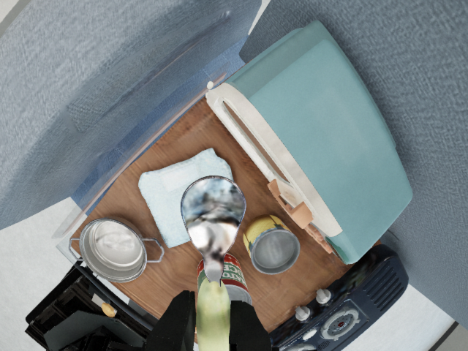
Measured from the fingertips, the dark blue toy stove at pixel (370, 286) is 37 centimeters away.
The silver pot at pixel (110, 242) sits 25 centimeters from the gripper's fingertips.
